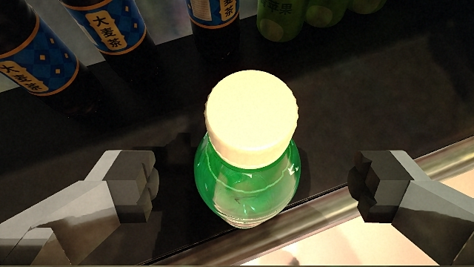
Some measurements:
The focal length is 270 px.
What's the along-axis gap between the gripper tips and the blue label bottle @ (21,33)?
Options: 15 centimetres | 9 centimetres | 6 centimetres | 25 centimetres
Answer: 15 centimetres
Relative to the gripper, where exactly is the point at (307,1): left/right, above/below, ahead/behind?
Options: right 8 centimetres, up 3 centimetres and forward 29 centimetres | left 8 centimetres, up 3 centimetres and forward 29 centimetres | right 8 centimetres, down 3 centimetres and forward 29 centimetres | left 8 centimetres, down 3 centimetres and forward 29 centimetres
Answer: right 8 centimetres, up 3 centimetres and forward 29 centimetres
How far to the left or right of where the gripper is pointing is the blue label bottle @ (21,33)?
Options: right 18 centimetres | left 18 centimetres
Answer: left 18 centimetres
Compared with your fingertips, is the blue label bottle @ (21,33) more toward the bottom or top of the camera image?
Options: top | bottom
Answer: top
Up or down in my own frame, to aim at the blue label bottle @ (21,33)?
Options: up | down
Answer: up
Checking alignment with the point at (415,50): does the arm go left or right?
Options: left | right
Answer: right
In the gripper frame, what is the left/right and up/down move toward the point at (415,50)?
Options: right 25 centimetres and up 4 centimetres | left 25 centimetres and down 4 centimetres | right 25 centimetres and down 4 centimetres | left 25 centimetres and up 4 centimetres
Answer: right 25 centimetres and down 4 centimetres
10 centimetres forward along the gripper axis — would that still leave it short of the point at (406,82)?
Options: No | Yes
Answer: Yes
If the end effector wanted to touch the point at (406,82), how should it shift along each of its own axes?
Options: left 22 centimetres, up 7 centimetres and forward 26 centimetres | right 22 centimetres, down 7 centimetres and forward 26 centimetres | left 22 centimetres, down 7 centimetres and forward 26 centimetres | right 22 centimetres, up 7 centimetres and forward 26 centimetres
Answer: right 22 centimetres, down 7 centimetres and forward 26 centimetres
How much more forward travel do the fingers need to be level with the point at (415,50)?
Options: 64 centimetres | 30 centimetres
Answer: 30 centimetres
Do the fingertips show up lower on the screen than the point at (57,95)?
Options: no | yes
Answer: yes
